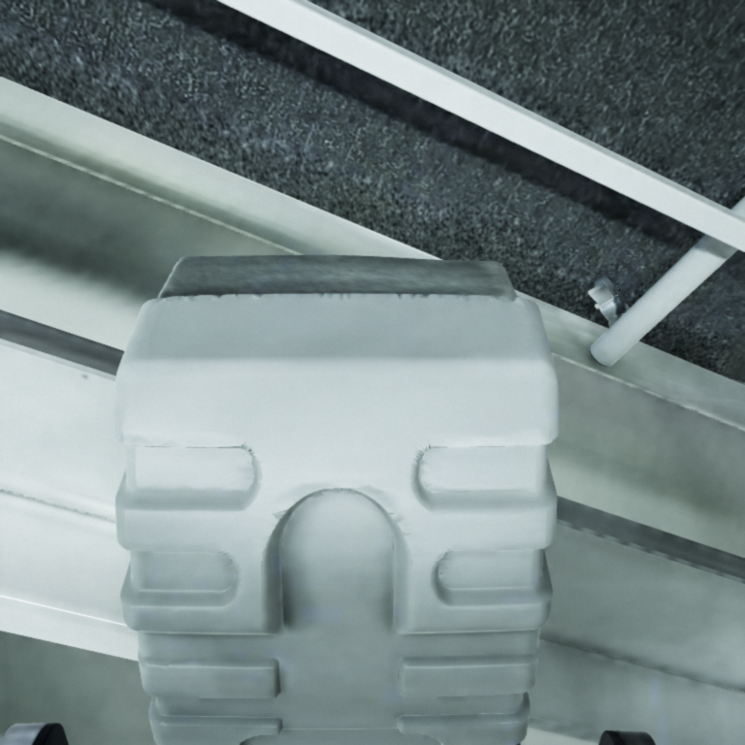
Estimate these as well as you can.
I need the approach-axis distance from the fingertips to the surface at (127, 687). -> 21.6cm ahead.
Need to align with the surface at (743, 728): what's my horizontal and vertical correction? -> You'd go 13.4cm to the right and 10.7cm down.
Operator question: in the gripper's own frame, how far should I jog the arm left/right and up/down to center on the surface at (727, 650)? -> Go 12.1cm to the right and 7.2cm down.
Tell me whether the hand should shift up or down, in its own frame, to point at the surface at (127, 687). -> The gripper should go down.
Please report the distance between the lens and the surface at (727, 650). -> I'd estimate 20.8cm.
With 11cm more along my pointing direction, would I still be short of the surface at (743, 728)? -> No.
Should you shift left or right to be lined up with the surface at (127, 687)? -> Left, judging by the image.
